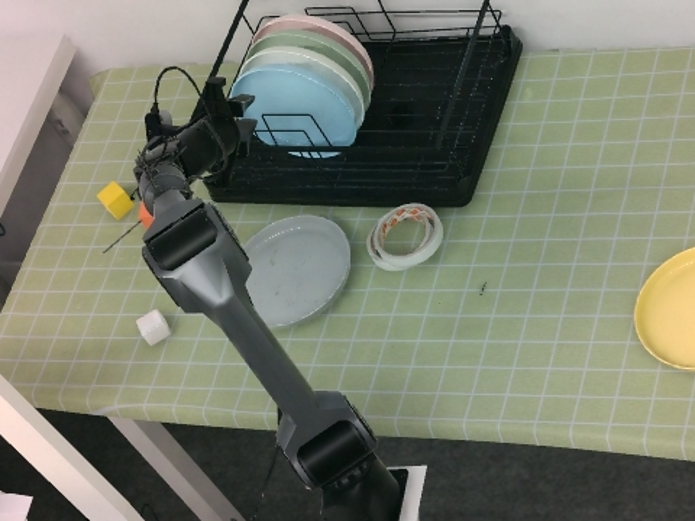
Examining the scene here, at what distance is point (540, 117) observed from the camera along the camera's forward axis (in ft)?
8.993

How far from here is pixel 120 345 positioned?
9.183 feet

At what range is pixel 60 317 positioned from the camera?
2.878 metres

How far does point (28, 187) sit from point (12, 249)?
259 mm

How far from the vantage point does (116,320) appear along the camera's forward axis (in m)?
2.830

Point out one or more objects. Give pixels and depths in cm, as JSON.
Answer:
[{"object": "yellow plate", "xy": [681, 314], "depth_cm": 245.3}, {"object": "black dish rack", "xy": [416, 90], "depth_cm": 285.1}, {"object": "white tape roll", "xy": [393, 259], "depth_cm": 264.7}, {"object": "yellow cube", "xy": [113, 193], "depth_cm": 293.4}, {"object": "small white cube", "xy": [154, 323], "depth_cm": 275.7}]

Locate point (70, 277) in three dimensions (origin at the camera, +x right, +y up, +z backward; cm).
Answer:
(-40.1, -2.4, -291.9)

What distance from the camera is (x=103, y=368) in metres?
2.786

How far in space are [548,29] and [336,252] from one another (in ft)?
1.436

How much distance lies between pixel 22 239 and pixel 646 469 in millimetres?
1310

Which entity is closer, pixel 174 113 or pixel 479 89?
pixel 479 89

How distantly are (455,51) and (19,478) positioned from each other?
1334 mm

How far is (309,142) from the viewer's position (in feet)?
9.364

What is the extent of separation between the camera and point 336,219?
277.9 centimetres

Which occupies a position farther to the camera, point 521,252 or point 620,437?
point 521,252

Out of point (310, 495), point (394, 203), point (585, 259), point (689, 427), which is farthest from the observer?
point (310, 495)

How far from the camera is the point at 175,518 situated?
3.514m

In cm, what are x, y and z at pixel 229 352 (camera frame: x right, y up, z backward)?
(-15.9, -12.4, -271.2)
